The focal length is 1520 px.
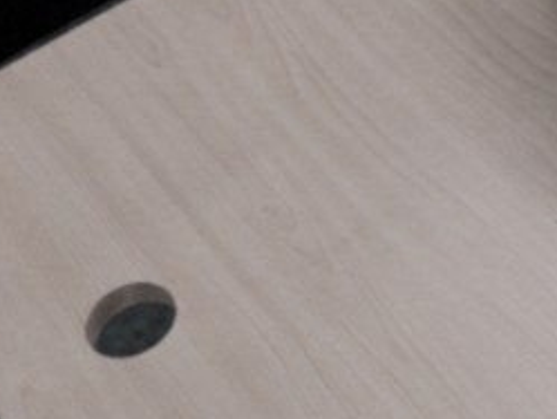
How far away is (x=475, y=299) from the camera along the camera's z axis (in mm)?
793

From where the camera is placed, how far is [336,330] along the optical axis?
80.2 cm

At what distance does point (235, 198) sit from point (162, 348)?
108 mm

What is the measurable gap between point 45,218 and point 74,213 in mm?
18

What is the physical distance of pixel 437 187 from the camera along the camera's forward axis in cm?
85.2

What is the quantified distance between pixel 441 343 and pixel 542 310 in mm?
55

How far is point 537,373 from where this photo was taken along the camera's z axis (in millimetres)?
752

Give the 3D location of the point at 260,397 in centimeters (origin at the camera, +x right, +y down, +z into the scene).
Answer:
(-0.9, 9.6, 78.6)

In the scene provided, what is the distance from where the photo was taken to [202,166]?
909mm

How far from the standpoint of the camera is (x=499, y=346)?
30.27 inches

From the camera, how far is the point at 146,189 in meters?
0.908

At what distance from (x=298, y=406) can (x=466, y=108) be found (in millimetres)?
218

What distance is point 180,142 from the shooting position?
0.928 meters

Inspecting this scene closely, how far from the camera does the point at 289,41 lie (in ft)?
3.168

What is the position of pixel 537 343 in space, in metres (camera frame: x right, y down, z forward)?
(0.132, 0.068, 0.764)

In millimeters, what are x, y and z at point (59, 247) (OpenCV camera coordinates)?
(-126, 22, 894)
